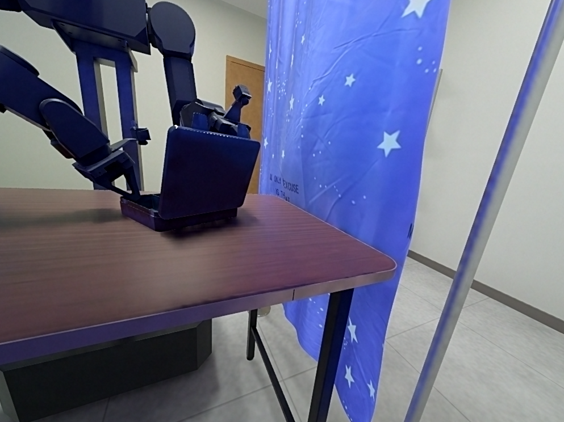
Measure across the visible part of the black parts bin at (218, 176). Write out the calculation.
Actual span: about 20.8 cm
Edges: (160, 231), (229, 135)
Span in pixels = sqrt((229 - 160)^2 + (231 - 135)^2) = 118 px
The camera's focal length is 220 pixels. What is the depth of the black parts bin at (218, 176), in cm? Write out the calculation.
Depth = focal length * actual span / span in pixels = 220 * 20.8 / 118 = 38.8 cm
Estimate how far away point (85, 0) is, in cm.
56.2
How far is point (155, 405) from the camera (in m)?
0.77
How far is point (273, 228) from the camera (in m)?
0.47
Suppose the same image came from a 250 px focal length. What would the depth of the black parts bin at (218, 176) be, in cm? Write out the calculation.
Depth = focal length * actual span / span in pixels = 250 * 20.8 / 118 = 44.1 cm
